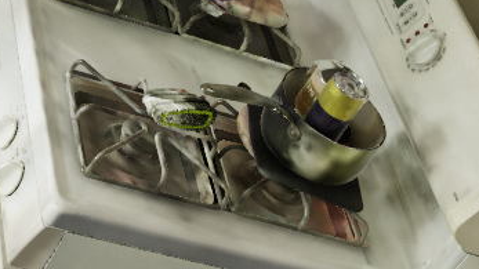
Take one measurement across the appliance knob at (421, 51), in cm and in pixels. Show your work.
Real size ≈ 5.4 cm
Opposite edges: (411, 61), (437, 36)
Size in the image = √((437 - 411)² + (61 - 36)²) = 36 px
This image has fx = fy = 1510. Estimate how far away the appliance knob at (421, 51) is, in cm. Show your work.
Distance = focal length · real size / size in the image = 1510 · 5.4 / 36 = 226.5 cm
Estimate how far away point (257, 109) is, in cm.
218.7
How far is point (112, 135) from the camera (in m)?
2.10
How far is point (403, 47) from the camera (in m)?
2.26
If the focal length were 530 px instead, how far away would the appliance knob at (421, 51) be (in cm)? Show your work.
Distance = focal length · real size / size in the image = 530 · 5.4 / 36 = 79.5 cm
